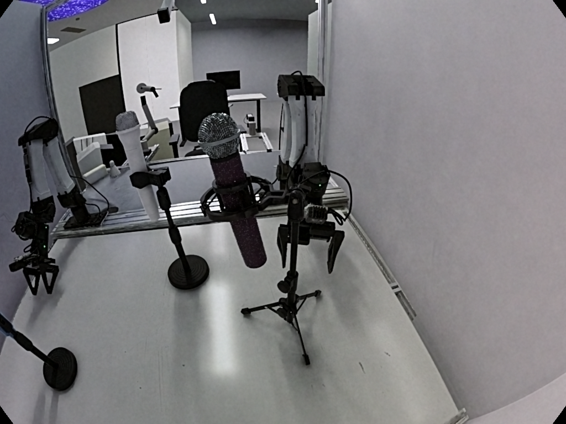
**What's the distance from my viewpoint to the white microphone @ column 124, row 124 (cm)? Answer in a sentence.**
That's 33.0 centimetres.

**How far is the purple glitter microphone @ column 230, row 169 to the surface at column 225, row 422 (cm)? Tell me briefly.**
Best guess: 40.4 centimetres.

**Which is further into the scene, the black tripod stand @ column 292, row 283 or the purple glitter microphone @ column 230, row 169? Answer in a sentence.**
The black tripod stand sits farther back.

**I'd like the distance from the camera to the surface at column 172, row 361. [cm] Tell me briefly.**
36.3 centimetres or so.

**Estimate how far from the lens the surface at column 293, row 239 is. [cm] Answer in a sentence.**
Its depth is about 31.7 centimetres.

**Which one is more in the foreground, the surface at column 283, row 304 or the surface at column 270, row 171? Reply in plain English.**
The surface at column 283, row 304, by the look of it.

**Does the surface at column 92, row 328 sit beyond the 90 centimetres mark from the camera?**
Nope.

